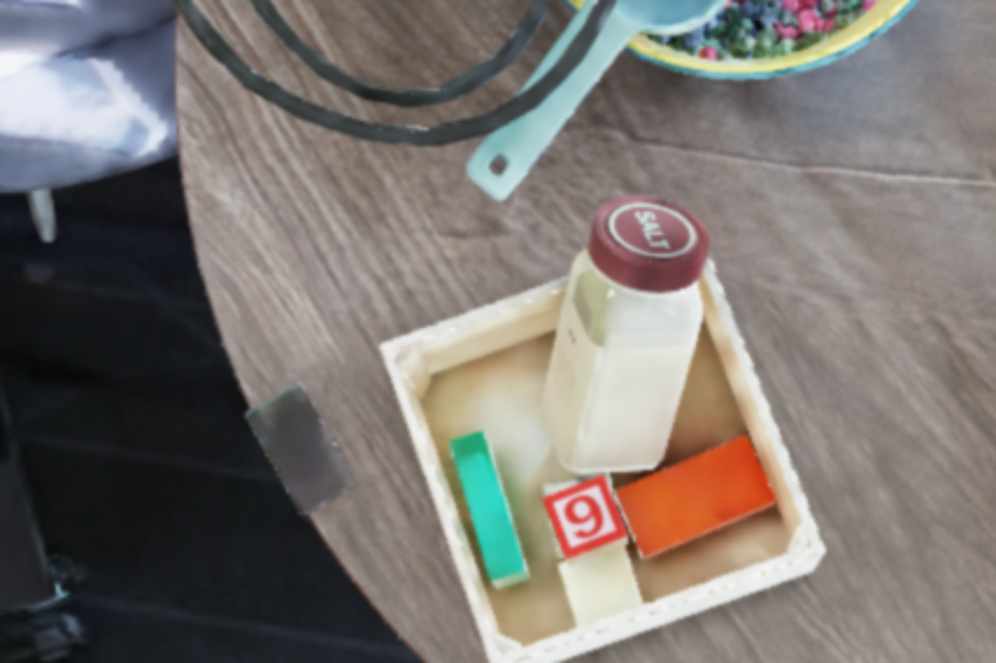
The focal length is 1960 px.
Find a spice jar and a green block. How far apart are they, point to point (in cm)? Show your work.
Spice jar: pixel (610, 375), depth ≈ 72.7 cm
Green block: pixel (508, 571), depth ≈ 75.8 cm
Gap in the image plane ≈ 8.4 cm
Depth gap = 75.8 - 72.7 = 3.1 cm
Straight-line distance = sqrt(gap in the image plane^2 + depth gap^2) = sqrt(8.4^2 + 3.1^2) = 9.0 cm
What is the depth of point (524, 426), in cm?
79.9
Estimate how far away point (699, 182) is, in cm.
81.9
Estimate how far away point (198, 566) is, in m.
1.85
